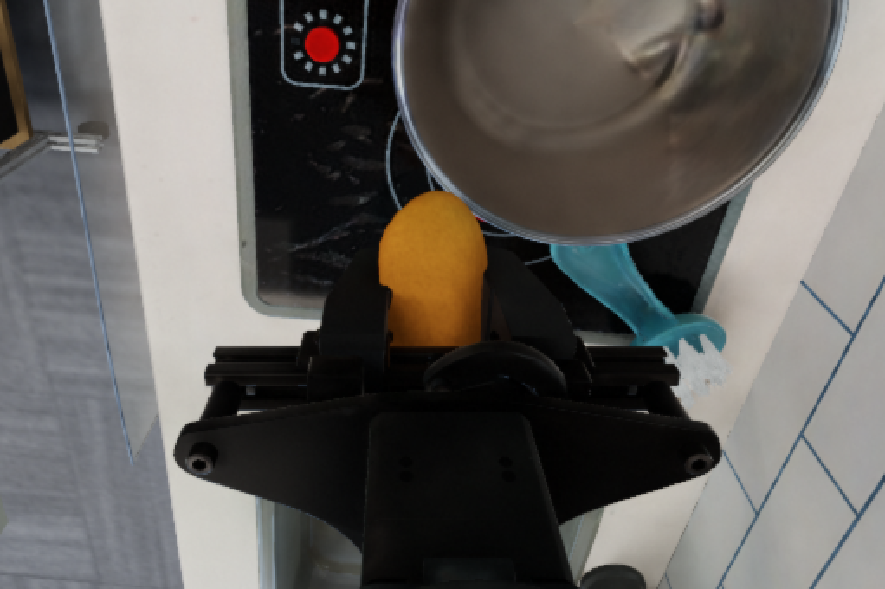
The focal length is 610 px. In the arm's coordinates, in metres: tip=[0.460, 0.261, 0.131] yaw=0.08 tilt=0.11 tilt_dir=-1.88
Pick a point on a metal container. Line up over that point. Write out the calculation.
Metal container: pixel (712, 32)
Going straight down, the gripper lands at: (431, 183)
Offset right in the picture ~ 0.091 m
Offset up in the picture ~ 0.058 m
Picture right, in the arm's axes = (cos(yaw), sin(yaw)) = (cos(0.08), sin(0.08)) = (0.997, 0.080)
Picture up, in the arm's axes = (-sin(yaw), cos(yaw)) = (-0.080, 0.997)
Move = offset right * picture right + offset up * picture up = 0.091 * (0.997, 0.080) + 0.058 * (-0.080, 0.997) = (0.086, 0.065) m
New position = tip + move = (0.460, 0.261) + (0.086, 0.065) = (0.546, 0.326) m
Distance to move = sqrt(0.086**2 + 0.065**2) = 0.108 m
Lined up before the move (within 0.02 m)? 0.108 >= 0.02, so no
